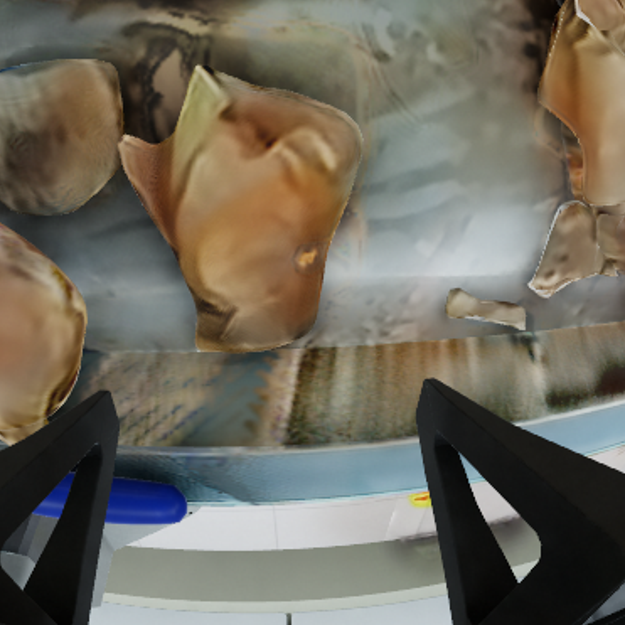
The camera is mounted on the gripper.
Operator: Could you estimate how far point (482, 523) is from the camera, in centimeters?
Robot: roughly 9.4 centimeters
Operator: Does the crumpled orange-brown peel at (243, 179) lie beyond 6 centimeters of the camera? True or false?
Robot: true
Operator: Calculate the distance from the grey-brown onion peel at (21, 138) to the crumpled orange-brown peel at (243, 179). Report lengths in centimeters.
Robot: roughly 9.3 centimeters
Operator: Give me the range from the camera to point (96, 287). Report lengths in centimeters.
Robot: roughly 19.0 centimeters
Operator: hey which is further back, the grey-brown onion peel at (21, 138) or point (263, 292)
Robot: point (263, 292)
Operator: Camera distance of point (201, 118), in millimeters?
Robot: roughly 134 millimeters
